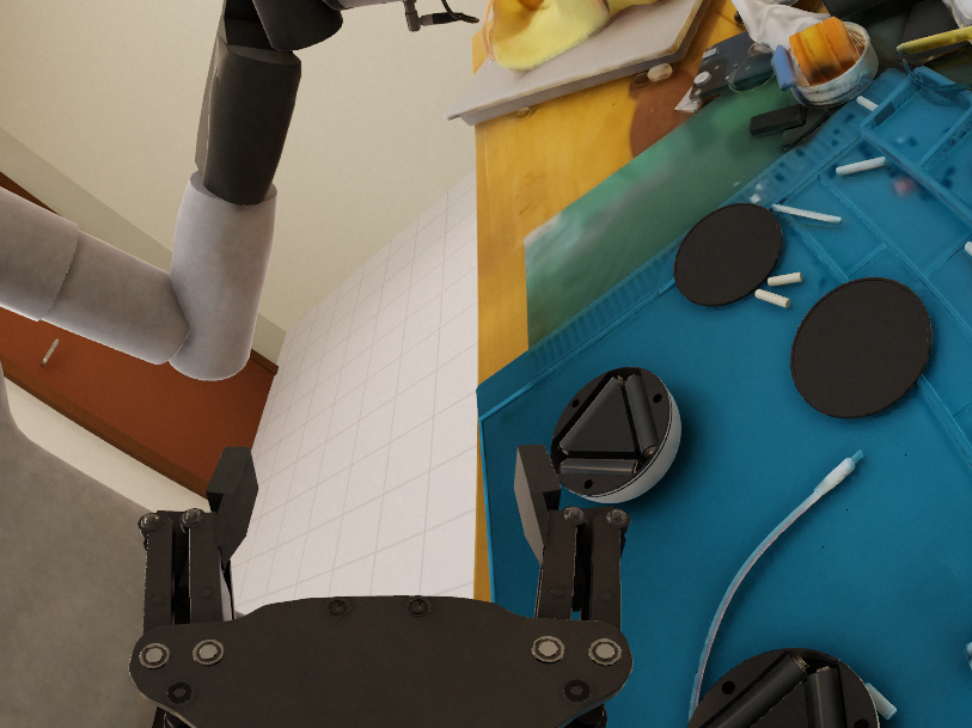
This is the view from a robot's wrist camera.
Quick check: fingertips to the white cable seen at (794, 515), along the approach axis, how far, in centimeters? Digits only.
1.2

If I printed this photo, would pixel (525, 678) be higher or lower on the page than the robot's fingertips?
Lower.

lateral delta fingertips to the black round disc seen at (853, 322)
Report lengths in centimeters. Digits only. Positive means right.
+19.5

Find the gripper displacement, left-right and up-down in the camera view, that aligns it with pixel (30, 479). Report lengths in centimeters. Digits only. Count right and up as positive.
(-20.2, -10.2)

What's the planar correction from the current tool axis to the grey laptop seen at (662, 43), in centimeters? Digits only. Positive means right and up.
(+21.9, +12.2)

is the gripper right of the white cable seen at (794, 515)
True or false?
False.

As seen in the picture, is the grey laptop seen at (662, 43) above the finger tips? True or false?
True.

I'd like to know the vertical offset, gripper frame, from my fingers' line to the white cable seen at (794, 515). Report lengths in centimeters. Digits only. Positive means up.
-4.0

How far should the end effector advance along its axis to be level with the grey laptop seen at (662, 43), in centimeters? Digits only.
36.2

